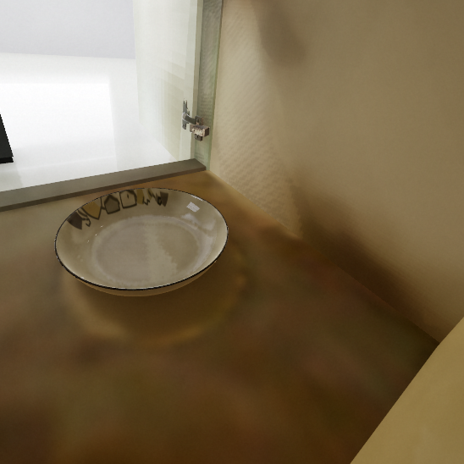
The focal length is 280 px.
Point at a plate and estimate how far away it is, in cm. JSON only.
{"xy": [101, 239], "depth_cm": 37.0}
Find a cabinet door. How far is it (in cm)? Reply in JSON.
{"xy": [171, 88], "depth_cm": 62.8}
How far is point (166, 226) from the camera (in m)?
0.41
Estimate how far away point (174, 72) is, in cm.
60.0
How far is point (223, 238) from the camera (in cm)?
36.2
